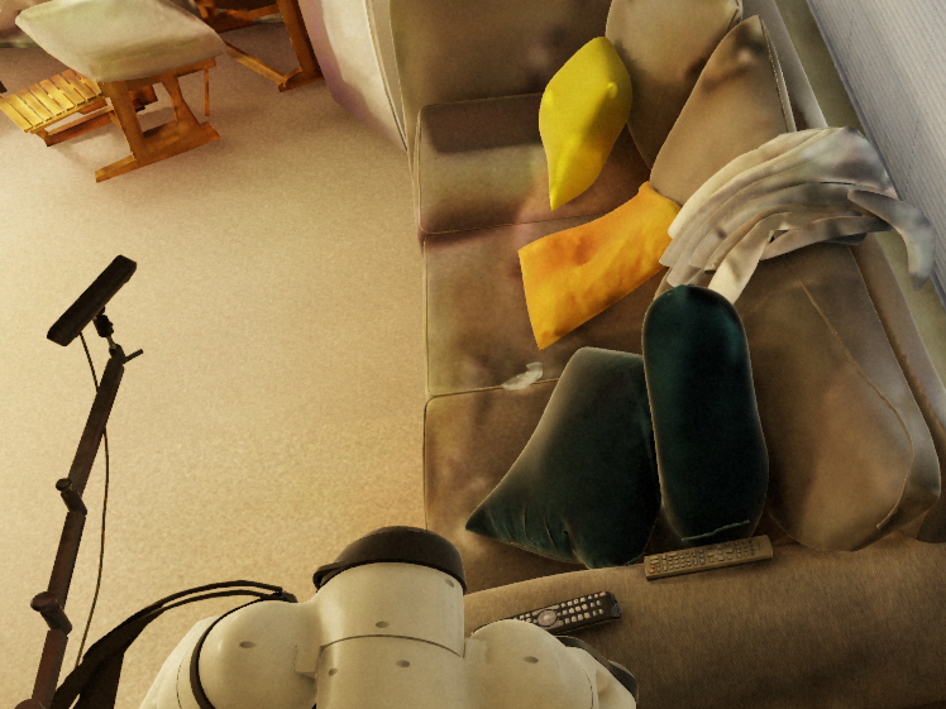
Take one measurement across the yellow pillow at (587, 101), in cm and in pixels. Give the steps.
Actual size: about 32.9 cm
Opposite edges: (549, 177), (614, 49)
Apparent size = sqrt((614 - 549)^2 + (177 - 49)^2) = 144 px
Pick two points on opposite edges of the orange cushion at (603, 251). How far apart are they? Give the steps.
Actual size: about 37.5 cm
Opposite edges: (526, 302), (677, 205)
Apparent size = sqrt((677 - 526)^2 + (302 - 205)^2) = 179 px
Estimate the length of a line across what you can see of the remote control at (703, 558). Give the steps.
Actual size: about 19.1 cm
Opposite edges: (645, 568), (771, 547)
Apparent size = sqrt((771 - 645)^2 + (568 - 547)^2) = 128 px
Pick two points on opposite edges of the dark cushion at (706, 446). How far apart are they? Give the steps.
Actual size: about 40.5 cm
Opposite edges: (701, 287), (710, 544)
Apparent size = sqrt((710 - 701)^2 + (544 - 287)^2) = 257 px
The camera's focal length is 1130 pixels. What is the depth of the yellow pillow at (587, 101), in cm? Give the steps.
Distance = focal length * actual size / apparent size = 1130 * 32.9 / 144 = 258.2 cm
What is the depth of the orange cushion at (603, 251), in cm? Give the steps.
Distance = focal length * actual size / apparent size = 1130 * 37.5 / 179 = 236.7 cm
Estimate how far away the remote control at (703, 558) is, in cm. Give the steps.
Distance = focal length * actual size / apparent size = 1130 * 19.1 / 128 = 168.6 cm
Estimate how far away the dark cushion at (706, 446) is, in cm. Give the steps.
Distance = focal length * actual size / apparent size = 1130 * 40.5 / 257 = 178.1 cm
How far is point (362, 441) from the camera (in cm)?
283.0
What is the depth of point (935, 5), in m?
2.07
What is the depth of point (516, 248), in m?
2.51
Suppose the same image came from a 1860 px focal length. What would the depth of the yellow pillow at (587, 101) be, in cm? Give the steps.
Distance = focal length * actual size / apparent size = 1860 * 32.9 / 144 = 425.0 cm
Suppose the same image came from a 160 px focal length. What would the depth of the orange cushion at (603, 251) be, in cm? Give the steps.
Distance = focal length * actual size / apparent size = 160 * 37.5 / 179 = 33.5 cm
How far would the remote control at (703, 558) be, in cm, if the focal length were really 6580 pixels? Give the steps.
Distance = focal length * actual size / apparent size = 6580 * 19.1 / 128 = 981.9 cm
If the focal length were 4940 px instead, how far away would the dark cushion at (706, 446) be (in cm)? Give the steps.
Distance = focal length * actual size / apparent size = 4940 * 40.5 / 257 = 778.5 cm
